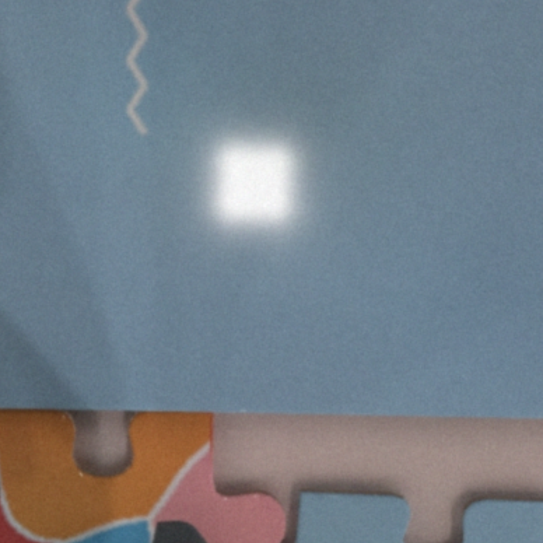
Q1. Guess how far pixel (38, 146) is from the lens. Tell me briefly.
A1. Around 3.0 inches.

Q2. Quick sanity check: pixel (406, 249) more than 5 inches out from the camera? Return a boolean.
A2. false

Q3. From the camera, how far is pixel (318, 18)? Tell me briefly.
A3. Close to 2.9 inches.

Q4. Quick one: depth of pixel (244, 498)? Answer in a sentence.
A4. It's 3.5 inches away.

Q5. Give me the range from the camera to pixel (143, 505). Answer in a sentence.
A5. That's 3.5 inches.

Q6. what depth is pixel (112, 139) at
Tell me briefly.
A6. 3.0 inches, roughly.

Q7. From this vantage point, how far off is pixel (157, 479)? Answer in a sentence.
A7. I'd estimate 3.5 inches.

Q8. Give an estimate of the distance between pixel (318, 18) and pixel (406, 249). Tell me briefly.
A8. Roughly 0.8 inches.

